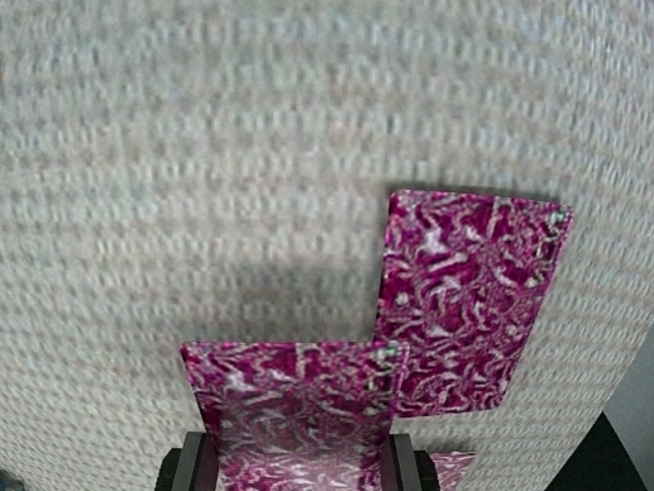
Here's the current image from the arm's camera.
* **end effector tip to the pink patterned card at (458,301) distance:** 2.8 in
